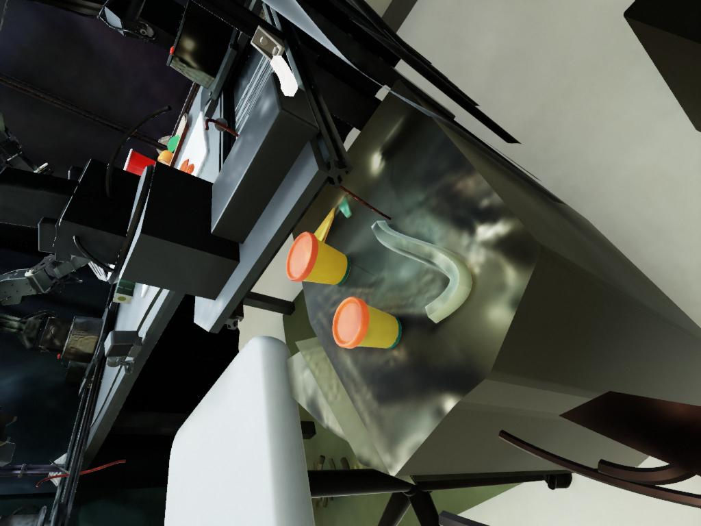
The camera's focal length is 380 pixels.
[request] What distance separates the dough tub located at column 380, row 330 from the camera in millimeters? Number only.
[reply] 384
[request] Estimate how far from the lens the spot at pixel column 11, row 383 is. Answer in millimeters. Number only.
[reply] 1155
[request] Does the spot at pixel column 142, row 194 lie beyond 130 millimetres of the camera? Write 1 for yes and 0 for no.
[reply] 1
[request] hey which is further back, the spot at pixel column 123, row 344 or the spot at pixel column 145, row 151
[reply] spot at pixel column 145, row 151
